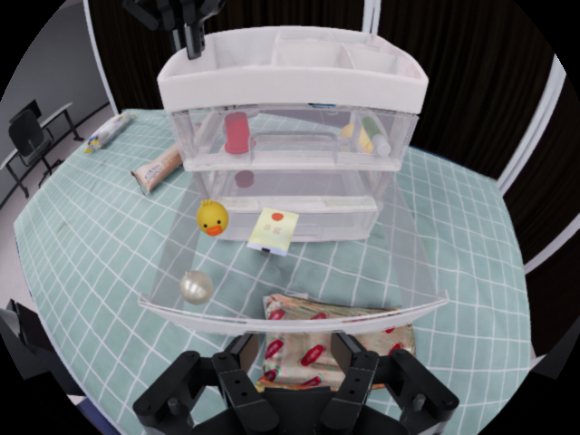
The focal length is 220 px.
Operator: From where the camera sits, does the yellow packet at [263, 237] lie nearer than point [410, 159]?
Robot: yes
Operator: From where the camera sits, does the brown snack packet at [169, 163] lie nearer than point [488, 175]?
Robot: yes
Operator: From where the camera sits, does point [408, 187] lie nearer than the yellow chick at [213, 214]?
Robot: no
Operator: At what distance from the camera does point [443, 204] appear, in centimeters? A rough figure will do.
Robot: 33 centimeters
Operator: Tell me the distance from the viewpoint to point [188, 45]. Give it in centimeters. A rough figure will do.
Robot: 14 centimeters
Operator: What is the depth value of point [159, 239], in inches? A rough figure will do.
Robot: 11 inches
